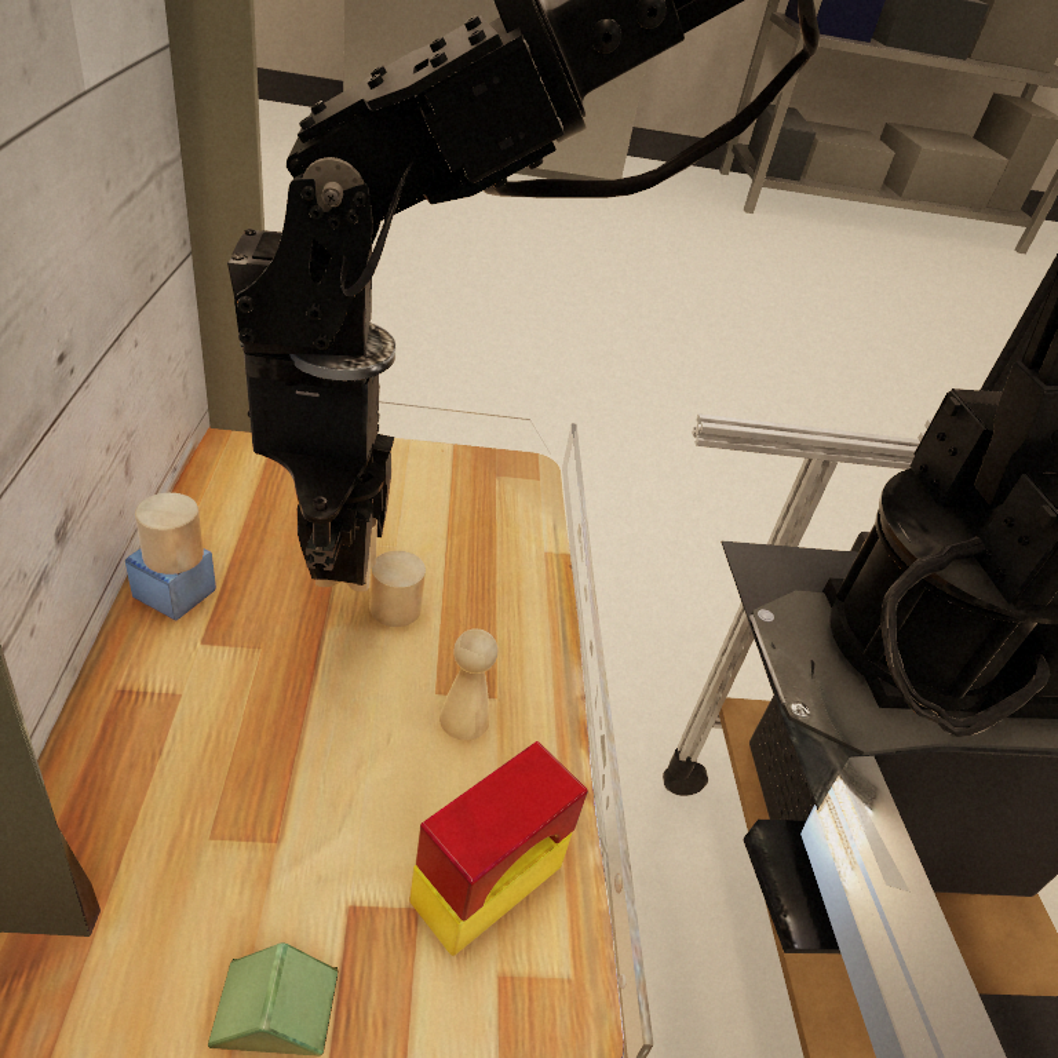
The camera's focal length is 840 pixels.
[request] Measure the cylinder @ (167, 513) for me, longest side.
[reply] 0.040 m
[request] If you measured the red arch @ (513, 813) with a tape, what would you get along its longest side?
[reply] 0.066 m
[request] To pick up the red arch @ (513, 813), how wide is it across?
[reply] 0.031 m
[request] I'm about to grab the green triangular prism @ (266, 1003). How wide is it?
[reply] 0.041 m
[request] please estimate depth for the green triangular prism @ (266, 1003)
[reply] 0.289 m
